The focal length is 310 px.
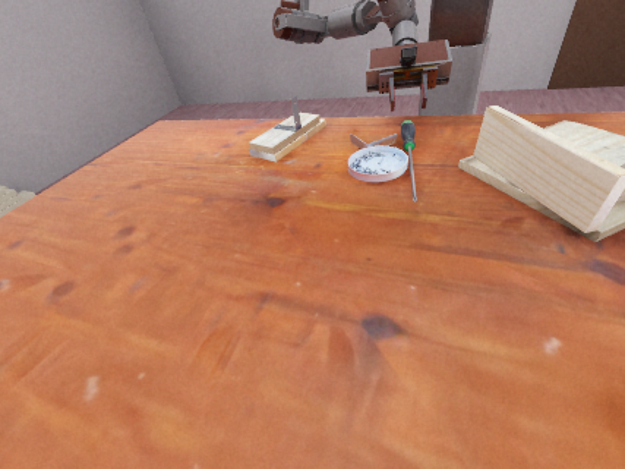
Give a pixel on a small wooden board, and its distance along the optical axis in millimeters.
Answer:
(315, 128), 653 millimeters

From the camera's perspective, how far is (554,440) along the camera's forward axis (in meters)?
0.22

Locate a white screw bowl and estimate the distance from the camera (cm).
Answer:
(397, 172), 48.1 cm

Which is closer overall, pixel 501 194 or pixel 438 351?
pixel 438 351

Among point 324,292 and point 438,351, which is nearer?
point 438,351

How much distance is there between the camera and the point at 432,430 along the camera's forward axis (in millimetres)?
232

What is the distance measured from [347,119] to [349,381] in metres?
0.58

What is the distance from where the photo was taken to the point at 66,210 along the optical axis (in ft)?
1.88

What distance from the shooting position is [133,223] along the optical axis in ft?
1.65

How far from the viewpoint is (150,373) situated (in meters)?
0.30

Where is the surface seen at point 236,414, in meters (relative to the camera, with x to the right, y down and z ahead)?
(-0.065, 0.152, 0.257)

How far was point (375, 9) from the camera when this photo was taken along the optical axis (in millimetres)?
742

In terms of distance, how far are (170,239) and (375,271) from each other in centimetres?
30.5

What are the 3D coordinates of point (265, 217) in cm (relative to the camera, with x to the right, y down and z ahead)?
(-7.2, -2.5, 46.1)

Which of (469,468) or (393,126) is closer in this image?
(469,468)

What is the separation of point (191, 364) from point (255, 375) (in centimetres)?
6.9

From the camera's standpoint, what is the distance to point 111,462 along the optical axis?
0.24 metres

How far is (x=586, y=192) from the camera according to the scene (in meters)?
0.32

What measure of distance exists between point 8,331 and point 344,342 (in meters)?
0.41
